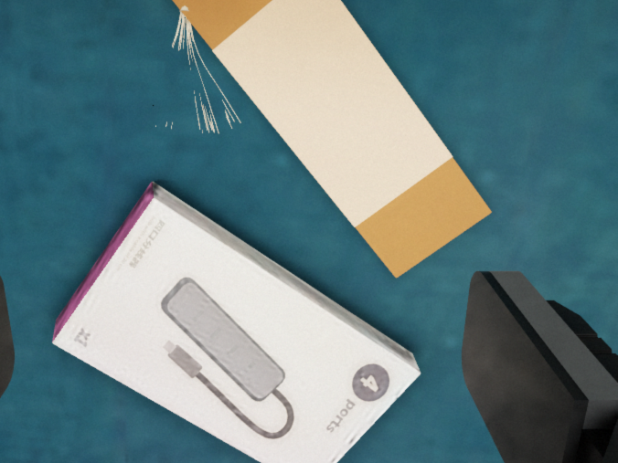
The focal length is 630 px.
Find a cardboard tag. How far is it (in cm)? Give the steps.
Location: (318, 40)
Edges: (273, 126), (376, 51)
Size in pixels = √((376 - 273)² + (126 - 51)²) = 127 px
Actual size ≈ 6.7 cm
Distance from the camera = focal length · actual size / size in pixels = 630 · 6.7 / 127 = 33.2 cm
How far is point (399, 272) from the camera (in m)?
0.38
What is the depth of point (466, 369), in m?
0.11
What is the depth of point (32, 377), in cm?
39.9
